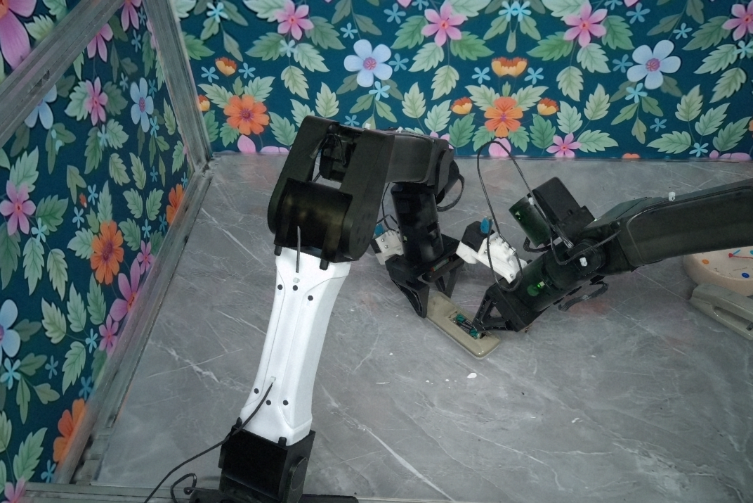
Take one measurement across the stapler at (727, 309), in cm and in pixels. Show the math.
Actual span ≈ 5.1 cm
Endpoints: (720, 322), (738, 292)
Apparent span = √((738 - 720)² + (322 - 292)²) = 35 px
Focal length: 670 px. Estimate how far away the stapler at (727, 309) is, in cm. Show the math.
Distance = focal length · actual span / apparent span = 670 · 5.1 / 35 = 97.6 cm
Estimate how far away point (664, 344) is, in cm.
96.2
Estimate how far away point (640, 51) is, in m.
1.161
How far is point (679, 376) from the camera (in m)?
0.923
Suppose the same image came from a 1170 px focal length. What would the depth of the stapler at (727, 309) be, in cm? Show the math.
Distance = focal length · actual span / apparent span = 1170 · 5.1 / 35 = 170.5 cm
